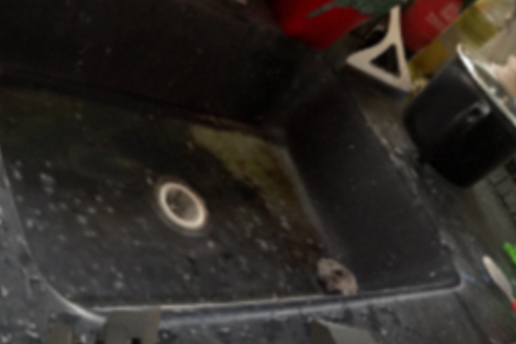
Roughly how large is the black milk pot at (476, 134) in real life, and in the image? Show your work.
Physical size ≈ 14.7 cm
Edge pixels: (421, 89), (492, 171)
Apparent size = √((492 - 421)² + (171 - 89)²) = 108 px
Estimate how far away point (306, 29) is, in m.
0.766
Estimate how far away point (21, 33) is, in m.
0.558
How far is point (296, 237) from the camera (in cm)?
70.8
